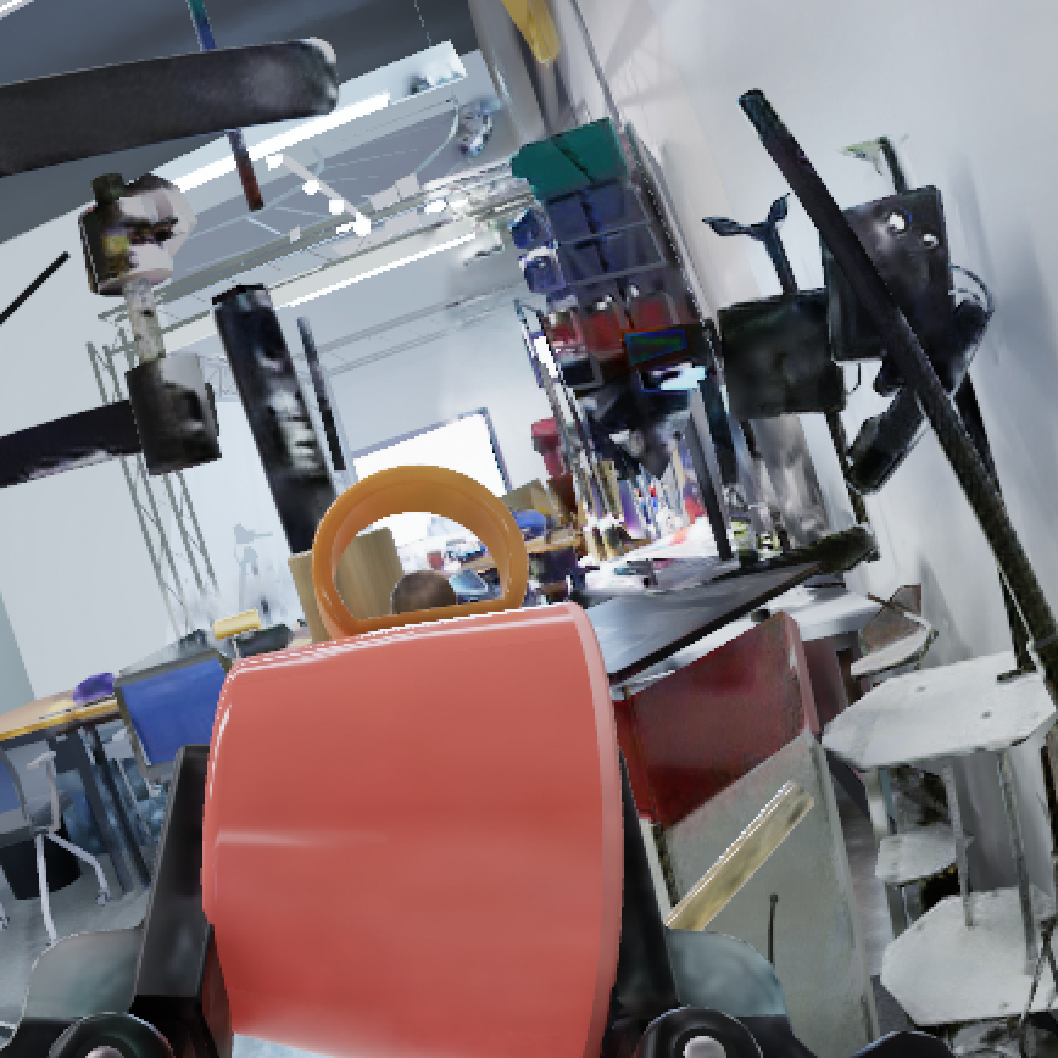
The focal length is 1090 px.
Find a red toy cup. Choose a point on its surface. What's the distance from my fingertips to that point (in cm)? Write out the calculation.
Where the fingertips would meet: at (394, 792), depth: about 13.3 cm
Red toy cup: at (398, 788), depth: about 10.2 cm
Ahead = object depth - fingertip depth = 10.2 - 13.3 = -3.1 cm
Right of the fingertips: about 0.0 cm
Down from the fingertips: about -0.6 cm
Total distance = sqrt(ahead^2 + right^2 + down^2) = sqrt((-3.1)^2 + 0.0^2 + (-0.6)^2) = 3.2 cm
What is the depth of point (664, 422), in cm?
194.9
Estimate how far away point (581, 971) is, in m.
0.10
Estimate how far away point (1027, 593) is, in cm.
68.6
